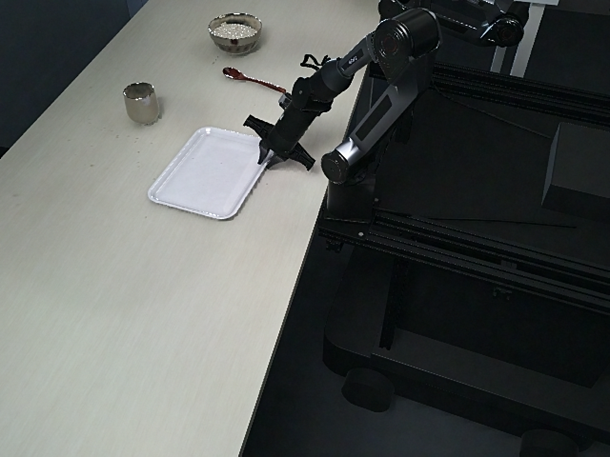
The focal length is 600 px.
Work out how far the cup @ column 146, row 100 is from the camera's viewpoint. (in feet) 4.4
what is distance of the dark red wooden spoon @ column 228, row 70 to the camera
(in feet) 5.0
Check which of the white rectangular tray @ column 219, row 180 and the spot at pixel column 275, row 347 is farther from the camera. white rectangular tray @ column 219, row 180
